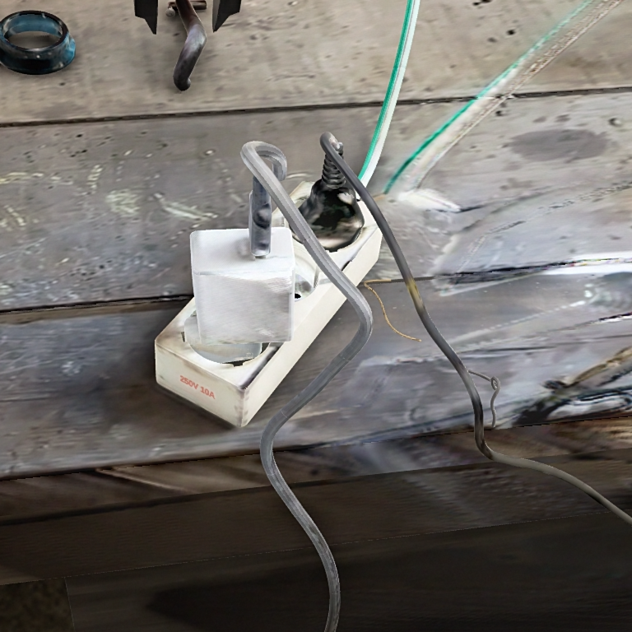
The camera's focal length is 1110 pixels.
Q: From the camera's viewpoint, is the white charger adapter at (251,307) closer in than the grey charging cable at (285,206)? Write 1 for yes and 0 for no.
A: 0
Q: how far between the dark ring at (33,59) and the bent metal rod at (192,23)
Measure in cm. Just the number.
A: 9.5
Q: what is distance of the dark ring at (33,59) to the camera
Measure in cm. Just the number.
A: 64.3
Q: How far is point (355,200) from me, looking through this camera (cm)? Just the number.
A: 53.2
